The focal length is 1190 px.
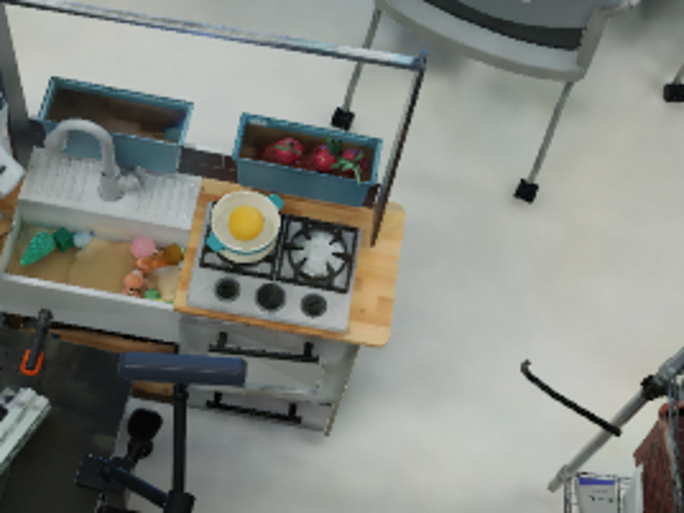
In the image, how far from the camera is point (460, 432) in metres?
2.69

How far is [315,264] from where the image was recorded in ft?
7.16

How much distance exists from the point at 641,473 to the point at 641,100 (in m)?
1.18

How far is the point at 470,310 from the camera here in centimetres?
284.0

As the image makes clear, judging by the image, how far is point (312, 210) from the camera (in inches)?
88.74

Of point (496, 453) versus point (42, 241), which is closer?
point (42, 241)

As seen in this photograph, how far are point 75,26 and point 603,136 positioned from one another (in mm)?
1415

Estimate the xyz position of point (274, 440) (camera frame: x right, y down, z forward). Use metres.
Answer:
(-0.150, 0.407, 2.630)

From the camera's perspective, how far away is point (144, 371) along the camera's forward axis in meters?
1.60

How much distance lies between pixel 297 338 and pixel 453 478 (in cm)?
65.9

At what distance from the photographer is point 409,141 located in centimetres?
304.6

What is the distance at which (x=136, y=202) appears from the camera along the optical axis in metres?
2.22

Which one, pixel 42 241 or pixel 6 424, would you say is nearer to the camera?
pixel 6 424

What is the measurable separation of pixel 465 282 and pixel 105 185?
1.04 metres

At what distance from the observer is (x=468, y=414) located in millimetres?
2714

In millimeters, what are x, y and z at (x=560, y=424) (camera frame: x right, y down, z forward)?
(503, 388, 2730)

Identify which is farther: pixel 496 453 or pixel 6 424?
pixel 496 453
